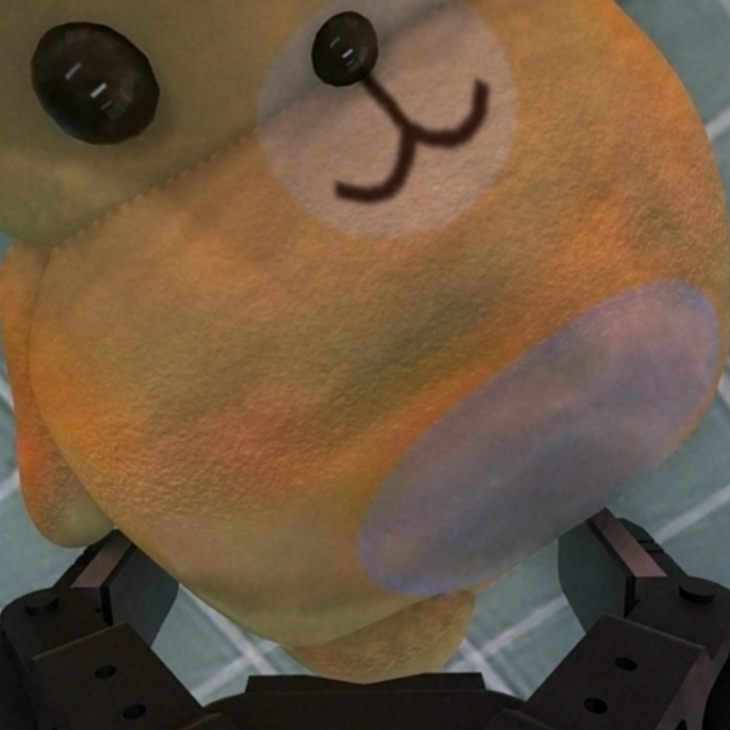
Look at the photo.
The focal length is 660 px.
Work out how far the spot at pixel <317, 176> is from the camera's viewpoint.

8.2cm

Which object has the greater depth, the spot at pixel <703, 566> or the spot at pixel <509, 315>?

The spot at pixel <703, 566>

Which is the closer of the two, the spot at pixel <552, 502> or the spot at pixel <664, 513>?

The spot at pixel <552, 502>

